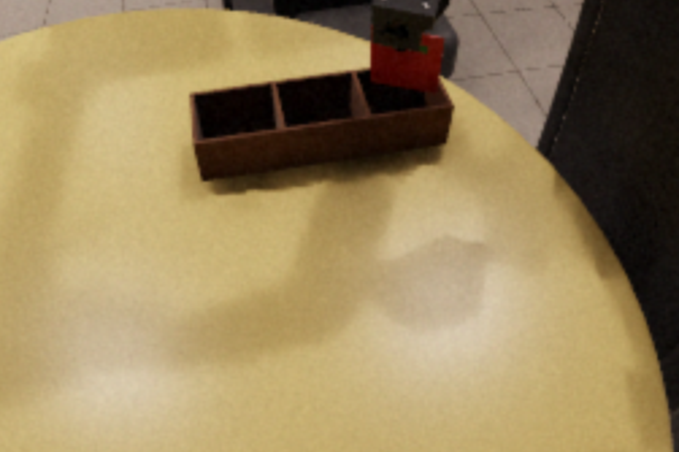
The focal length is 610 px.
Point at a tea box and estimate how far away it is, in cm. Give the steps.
Pixel: (342, 98)
Edge pixels: (192, 137), (451, 100)
Size in the image = sqrt((451 - 192)**2 + (137 - 100)**2) = 262 px
Physical size ~ 25.4 cm
Depth = focal length * physical size / size in the image = 610 * 25.4 / 262 = 59.1 cm
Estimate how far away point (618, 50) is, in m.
0.484
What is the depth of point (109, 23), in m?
0.757
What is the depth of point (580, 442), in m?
0.369
